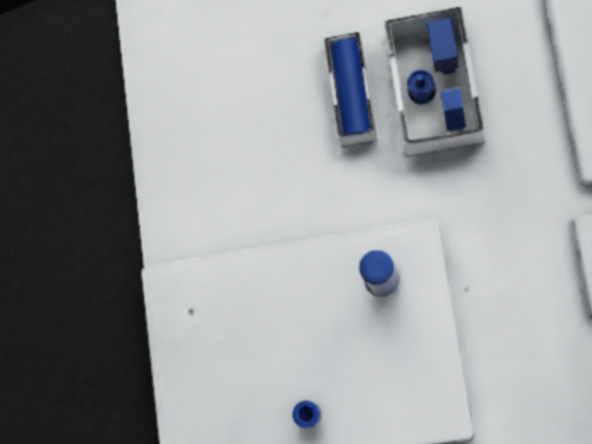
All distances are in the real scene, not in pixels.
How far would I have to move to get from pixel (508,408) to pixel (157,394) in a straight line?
17.0 centimeters

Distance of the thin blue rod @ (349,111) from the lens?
54.8 centimeters

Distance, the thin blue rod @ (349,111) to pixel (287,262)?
8.2 centimeters

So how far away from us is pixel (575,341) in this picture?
52.1 centimeters

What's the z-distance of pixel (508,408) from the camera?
52.0 centimeters

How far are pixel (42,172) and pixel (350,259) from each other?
17.9 centimeters

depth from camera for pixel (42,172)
59.3 centimeters

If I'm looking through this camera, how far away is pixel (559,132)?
54.3 centimeters

